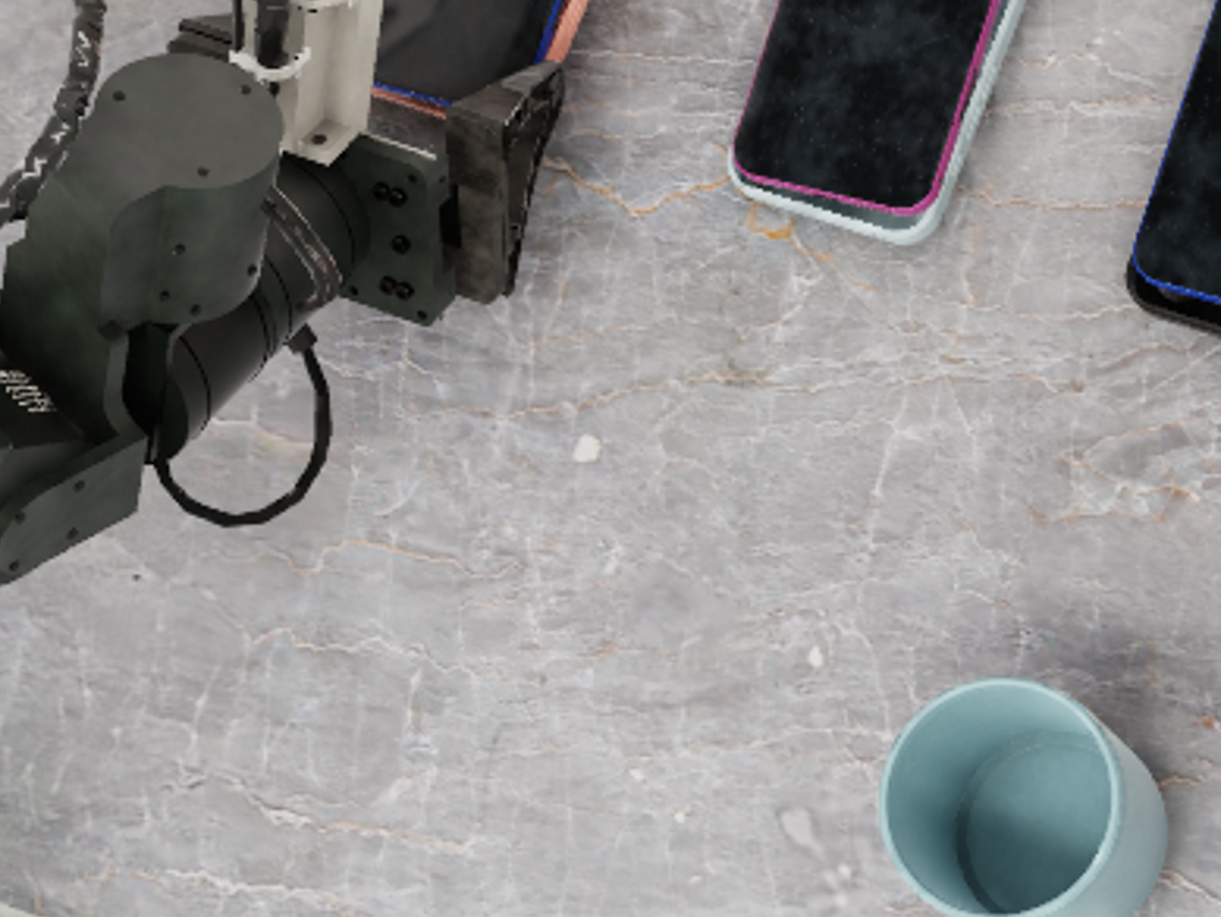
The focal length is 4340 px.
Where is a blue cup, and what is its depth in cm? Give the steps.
Location: (971, 840)
Edges: (936, 910), (1104, 725)
Size in pixels = √((1104 - 936)² + (910 - 725)²) = 250 px
True size ≈ 7.2 cm
Distance = focal length · true size / size in pixels = 4340 · 7.2 / 250 = 125.0 cm
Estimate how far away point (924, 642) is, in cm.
135.6
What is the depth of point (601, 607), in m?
1.402
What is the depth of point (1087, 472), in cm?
135.0
